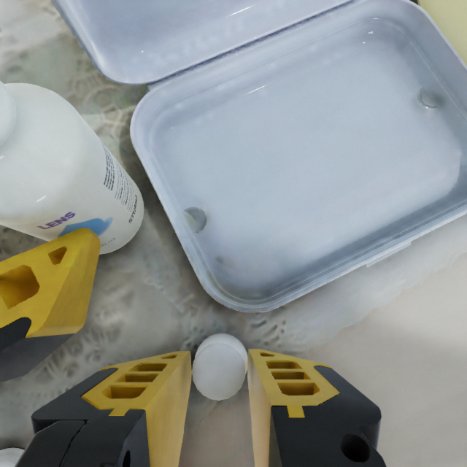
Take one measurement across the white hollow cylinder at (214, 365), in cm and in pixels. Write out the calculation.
True span: about 2.0 cm
Edge pixels: (194, 359), (245, 374)
Span in the image = sqrt((245 - 194)^2 + (374 - 359)^2) = 53 px
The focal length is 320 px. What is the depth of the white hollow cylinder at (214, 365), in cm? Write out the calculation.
Distance from the camera = focal length * true span / span in the image = 320 * 2.0 / 53 = 12.1 cm
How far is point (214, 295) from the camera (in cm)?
13.2
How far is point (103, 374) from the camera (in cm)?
10.1
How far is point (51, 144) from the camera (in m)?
0.09
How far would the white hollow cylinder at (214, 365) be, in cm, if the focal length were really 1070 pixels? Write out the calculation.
Distance from the camera = focal length * true span / span in the image = 1070 * 2.0 / 53 = 40.4 cm
